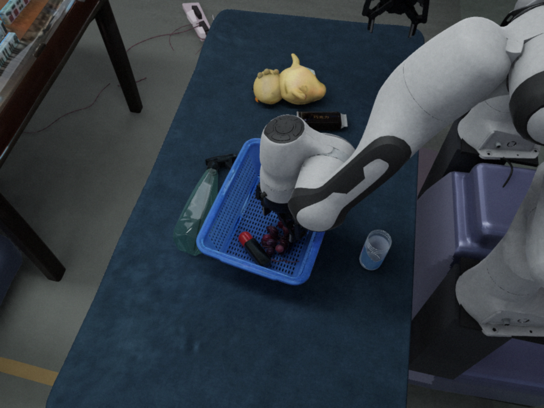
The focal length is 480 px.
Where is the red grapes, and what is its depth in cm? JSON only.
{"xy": [273, 234], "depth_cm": 113.3}
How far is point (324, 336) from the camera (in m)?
1.034
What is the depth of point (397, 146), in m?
0.665
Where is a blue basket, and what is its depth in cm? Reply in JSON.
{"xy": [203, 236], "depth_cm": 104.7}
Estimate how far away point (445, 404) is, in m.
1.670
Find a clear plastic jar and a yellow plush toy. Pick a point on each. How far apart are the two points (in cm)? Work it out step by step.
Clear plastic jar: at (378, 244), depth ≈ 110.5 cm
Yellow plush toy: at (275, 87), depth ≈ 134.1 cm
Offset in the image plane ≈ 48.3 cm
Depth offset = 134.1 - 110.5 = 23.6 cm
Straight-line distance = √(offset in the image plane² + depth offset²) = √(48.3² + 23.6²) = 53.8 cm
